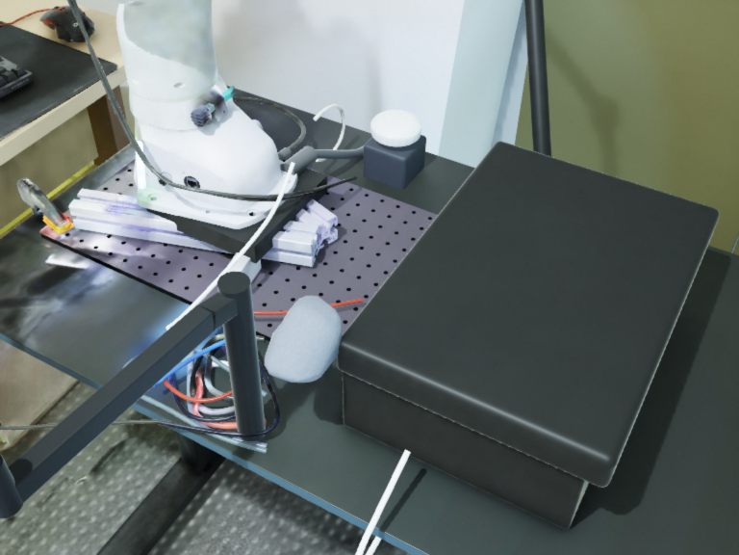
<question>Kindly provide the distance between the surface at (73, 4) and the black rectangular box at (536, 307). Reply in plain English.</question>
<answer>Straight line: 0.61 m.</answer>
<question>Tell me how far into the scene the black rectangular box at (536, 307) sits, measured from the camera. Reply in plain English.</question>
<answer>It's roughly 0.87 m from the lens.</answer>
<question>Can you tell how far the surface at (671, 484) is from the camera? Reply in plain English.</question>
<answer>Around 0.88 m.</answer>
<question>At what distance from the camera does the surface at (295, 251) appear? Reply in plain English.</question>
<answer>I'd estimate 1.08 m.</answer>
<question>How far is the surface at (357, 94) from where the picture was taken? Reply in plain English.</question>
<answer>I'd estimate 1.85 m.</answer>
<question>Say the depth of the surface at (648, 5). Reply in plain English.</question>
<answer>Close to 1.84 m.</answer>
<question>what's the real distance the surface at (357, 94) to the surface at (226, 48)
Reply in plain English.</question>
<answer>approx 0.34 m</answer>
